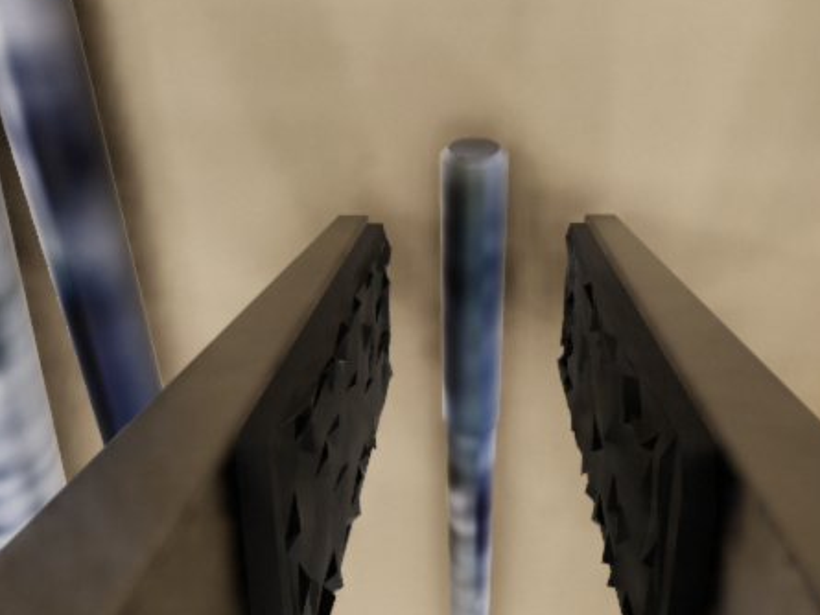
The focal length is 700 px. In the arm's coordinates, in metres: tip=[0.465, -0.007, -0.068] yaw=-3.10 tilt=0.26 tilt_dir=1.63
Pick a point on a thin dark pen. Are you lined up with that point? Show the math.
Thin dark pen: at (468, 450)
Going straight down, the gripper lands at: (476, 268)
Error right in the picture ~ -0.001 m
Error up in the picture ~ -0.028 m
Picture right, in the arm's axes = (cos(yaw), sin(yaw)) = (cos(-3.10), sin(-3.10)) = (-0.999, -0.042)
Picture up, in the arm's axes = (-sin(yaw), cos(yaw)) = (0.042, -0.999)
Move = error right * picture right + error up * picture up = -0.001 * (-0.999, -0.042) + (-0.028) * (0.042, -0.999) = (0.000, 0.028) m
New position = tip + move = (0.465, -0.007) + (0.000, 0.028) = (0.465, 0.021) m
Distance to move = sqrt(0.000**2 + 0.028**2) = 0.028 m
Lined up (within 0.02 m)? 0.028 >= 0.02, so no
